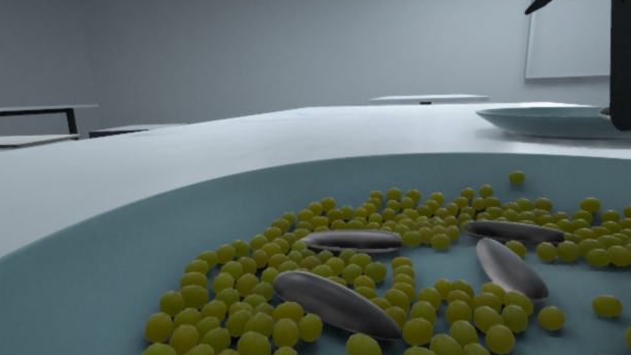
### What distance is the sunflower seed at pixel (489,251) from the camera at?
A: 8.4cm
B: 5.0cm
A

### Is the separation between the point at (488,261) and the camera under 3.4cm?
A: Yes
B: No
B

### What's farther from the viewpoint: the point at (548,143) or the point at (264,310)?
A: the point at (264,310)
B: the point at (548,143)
B

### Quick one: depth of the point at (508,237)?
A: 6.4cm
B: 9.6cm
B

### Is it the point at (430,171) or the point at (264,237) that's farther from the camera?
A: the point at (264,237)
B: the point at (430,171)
B

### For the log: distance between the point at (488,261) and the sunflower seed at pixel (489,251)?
0.5cm

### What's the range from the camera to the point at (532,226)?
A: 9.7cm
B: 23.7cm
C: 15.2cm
A

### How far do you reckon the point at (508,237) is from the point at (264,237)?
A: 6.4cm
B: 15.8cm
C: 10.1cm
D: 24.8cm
A

